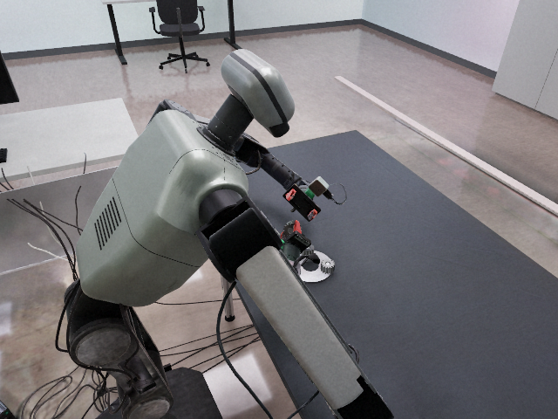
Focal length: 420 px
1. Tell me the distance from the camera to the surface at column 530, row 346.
approx. 1.05 m
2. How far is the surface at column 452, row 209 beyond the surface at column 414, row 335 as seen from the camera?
approx. 0.44 m
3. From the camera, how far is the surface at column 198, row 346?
approx. 2.10 m
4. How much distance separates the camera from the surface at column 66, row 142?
approx. 2.21 m
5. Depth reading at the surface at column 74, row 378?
approx. 1.97 m
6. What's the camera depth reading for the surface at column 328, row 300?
approx. 1.17 m
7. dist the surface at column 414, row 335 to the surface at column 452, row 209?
approx. 0.62 m
